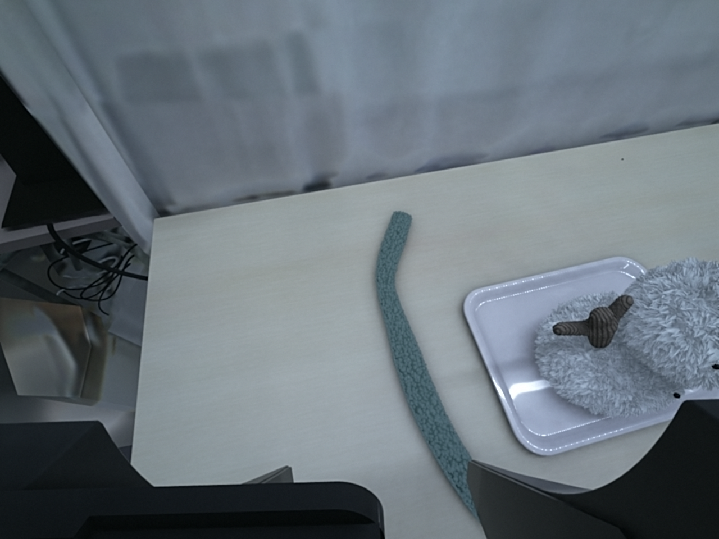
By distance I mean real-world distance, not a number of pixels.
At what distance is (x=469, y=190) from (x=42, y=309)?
3.348 feet

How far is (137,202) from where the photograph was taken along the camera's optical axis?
47.1cm

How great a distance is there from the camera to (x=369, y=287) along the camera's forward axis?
0.455 meters

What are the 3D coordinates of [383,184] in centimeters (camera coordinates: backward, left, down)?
(-54.1, -3.9, -13.7)

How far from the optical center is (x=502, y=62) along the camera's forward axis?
0.446m

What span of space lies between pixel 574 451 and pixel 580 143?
55.2 centimetres

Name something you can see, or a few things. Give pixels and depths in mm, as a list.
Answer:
- teal scarf (424, 402): 369 mm
- plush snowman (636, 331): 291 mm

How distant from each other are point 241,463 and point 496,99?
580mm

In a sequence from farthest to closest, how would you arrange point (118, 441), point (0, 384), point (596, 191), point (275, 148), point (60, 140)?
point (0, 384) → point (118, 441) → point (596, 191) → point (275, 148) → point (60, 140)

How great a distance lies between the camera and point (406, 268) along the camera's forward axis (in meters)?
0.469

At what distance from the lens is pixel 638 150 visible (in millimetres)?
579

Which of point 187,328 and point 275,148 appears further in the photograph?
point 275,148

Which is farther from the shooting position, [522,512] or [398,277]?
[398,277]

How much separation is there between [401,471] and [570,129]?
612 millimetres

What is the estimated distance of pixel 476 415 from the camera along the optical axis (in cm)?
38.0

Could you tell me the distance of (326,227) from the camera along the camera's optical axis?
501 mm

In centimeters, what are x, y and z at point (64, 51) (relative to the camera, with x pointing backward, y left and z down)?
(-33.3, 29.3, -21.6)

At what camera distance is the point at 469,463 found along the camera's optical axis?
137 millimetres
